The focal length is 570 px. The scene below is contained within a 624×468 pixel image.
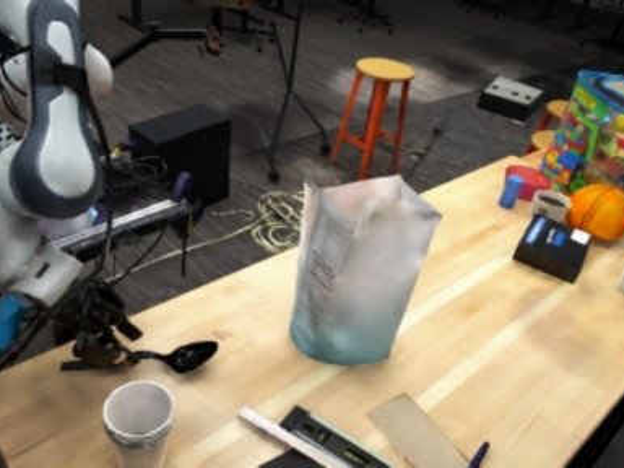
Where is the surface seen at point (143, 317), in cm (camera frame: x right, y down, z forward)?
(-27.6, 13.7, 92.5)

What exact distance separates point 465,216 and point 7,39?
1.272 meters

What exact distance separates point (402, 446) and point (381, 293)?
213 mm

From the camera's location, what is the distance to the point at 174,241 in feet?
8.883

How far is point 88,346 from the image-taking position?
0.718 meters

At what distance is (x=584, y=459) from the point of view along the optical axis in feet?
5.871

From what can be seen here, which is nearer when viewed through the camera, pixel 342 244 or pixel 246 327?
pixel 342 244

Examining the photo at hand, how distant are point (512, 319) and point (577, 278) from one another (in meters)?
0.244

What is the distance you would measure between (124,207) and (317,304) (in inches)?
26.79

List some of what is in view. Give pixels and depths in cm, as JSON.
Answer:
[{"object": "black spoon", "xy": [195, 355], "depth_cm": 86.3}, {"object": "long white strip", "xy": [278, 434], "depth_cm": 76.4}]

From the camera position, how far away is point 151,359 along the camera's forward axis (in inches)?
33.66

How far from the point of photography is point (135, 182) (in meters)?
1.384

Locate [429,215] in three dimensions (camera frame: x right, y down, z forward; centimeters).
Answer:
(16.4, -2.6, 81.0)

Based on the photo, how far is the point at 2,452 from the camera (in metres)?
0.694

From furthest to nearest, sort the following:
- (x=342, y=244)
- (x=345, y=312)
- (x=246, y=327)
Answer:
(x=246, y=327) → (x=345, y=312) → (x=342, y=244)

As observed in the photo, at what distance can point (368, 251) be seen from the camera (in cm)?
81.3

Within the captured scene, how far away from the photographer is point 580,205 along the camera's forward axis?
53.25 inches

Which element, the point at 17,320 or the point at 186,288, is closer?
the point at 17,320
